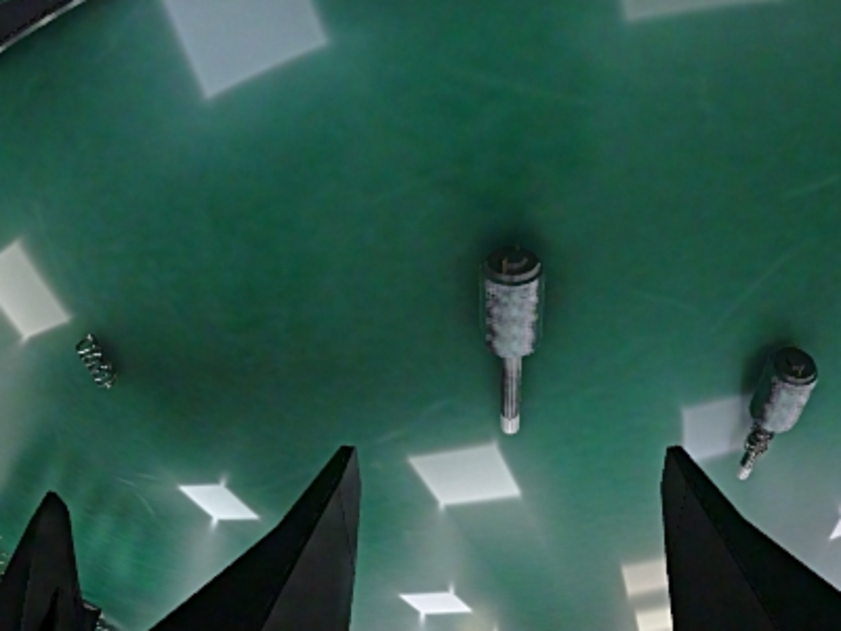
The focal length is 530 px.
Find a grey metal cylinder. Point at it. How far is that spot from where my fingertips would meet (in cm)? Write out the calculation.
Where the fingertips would meet: at (513, 501), depth ≈ 10.8 cm
Grey metal cylinder: at (518, 314), depth ≈ 16.2 cm
Forward = object depth − fingertip depth = 16.2 − 10.8 = 5.4 cm
Right of the fingertips ≈ 0.3 cm
Down from the fingertips ≈ -3.8 cm
Straight-line distance = √(forward² + right² + down²) = √(5.4² + 0.3² + (-3.8)²) = 6.6 cm
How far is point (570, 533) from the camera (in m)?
0.296
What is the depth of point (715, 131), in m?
0.147
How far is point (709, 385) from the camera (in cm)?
21.6
